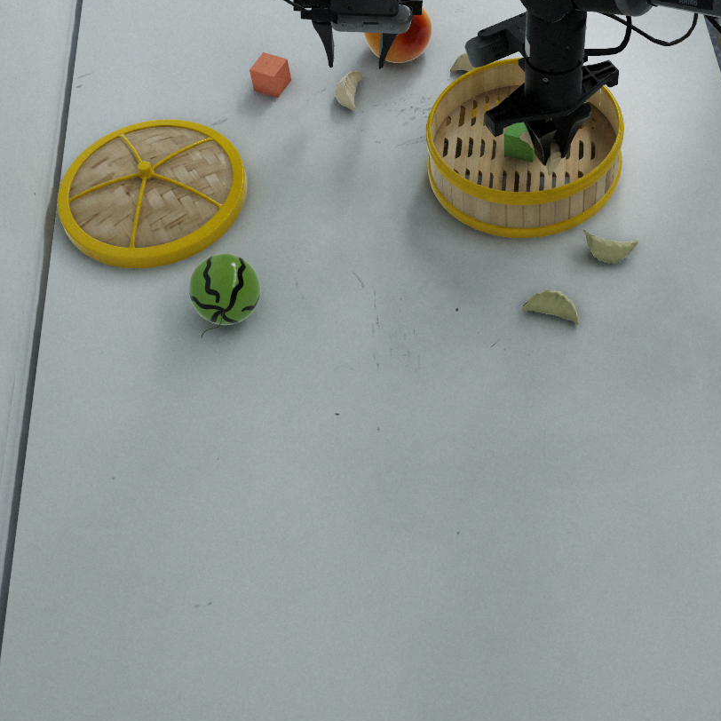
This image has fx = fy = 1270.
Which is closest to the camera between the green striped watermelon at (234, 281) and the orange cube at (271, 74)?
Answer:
The green striped watermelon
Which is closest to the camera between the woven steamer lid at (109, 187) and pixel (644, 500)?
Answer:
Pixel (644, 500)
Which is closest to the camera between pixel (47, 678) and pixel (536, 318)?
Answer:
Pixel (47, 678)
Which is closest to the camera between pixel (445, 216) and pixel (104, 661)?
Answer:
Pixel (104, 661)
